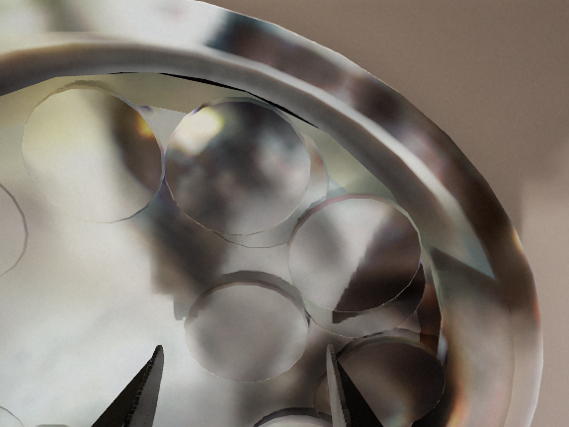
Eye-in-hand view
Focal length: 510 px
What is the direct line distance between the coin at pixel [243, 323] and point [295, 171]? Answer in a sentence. The direct distance between the coin at pixel [243, 323] and point [295, 171] works out to 33 millimetres.
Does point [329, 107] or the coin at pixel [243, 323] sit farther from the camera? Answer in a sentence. Checking point [329, 107] against the coin at pixel [243, 323], the farther from the camera turns out to be the coin at pixel [243, 323].
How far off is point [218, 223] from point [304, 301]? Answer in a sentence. Measured in 3D, the distance from point [304, 301] to point [218, 223] is 25 millimetres.
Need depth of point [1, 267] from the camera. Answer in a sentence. From the viewpoint of this photo, point [1, 267] is 96 millimetres away.
